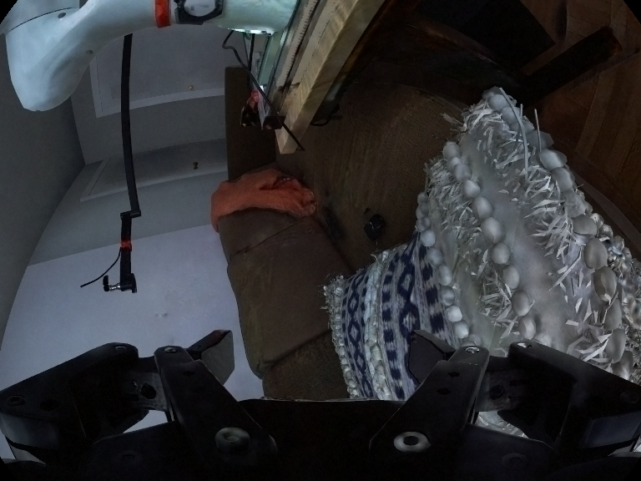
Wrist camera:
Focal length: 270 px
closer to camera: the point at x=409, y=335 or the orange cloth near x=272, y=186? Pretty sure it's the point at x=409, y=335.
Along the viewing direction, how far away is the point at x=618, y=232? 0.232 metres from the camera.
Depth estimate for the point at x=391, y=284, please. Its depth is about 0.276 metres.
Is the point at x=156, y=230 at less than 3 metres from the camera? yes
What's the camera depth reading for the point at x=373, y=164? Maybe 0.646 metres.
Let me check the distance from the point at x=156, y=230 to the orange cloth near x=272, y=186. 0.990 metres or so.
